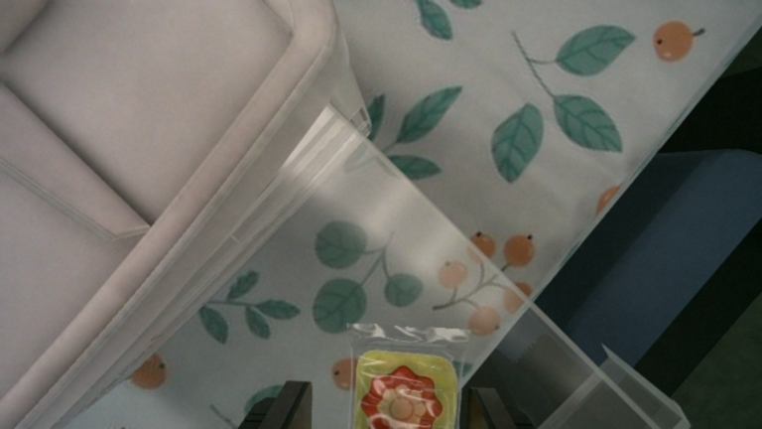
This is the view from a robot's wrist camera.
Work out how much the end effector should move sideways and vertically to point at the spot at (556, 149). Getting the TCP in line with the spot at (556, 149) takes 9.6 cm right and 8.9 cm up.
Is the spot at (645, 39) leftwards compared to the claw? nope
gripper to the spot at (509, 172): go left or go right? To reach the spot at (509, 172), the hand has to go right.
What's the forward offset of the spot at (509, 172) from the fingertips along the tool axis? To be level with the spot at (509, 172), the gripper must still advance 16.5 cm.
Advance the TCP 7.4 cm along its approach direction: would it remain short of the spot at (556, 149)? yep
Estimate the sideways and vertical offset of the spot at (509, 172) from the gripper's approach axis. To line the gripper up with the spot at (509, 172) in its own frame, it should move 6.9 cm right and 7.6 cm up.
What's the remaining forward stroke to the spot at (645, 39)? Moving straight along its axis, the tool tip reaches the level of the spot at (645, 39) after 16.3 cm.
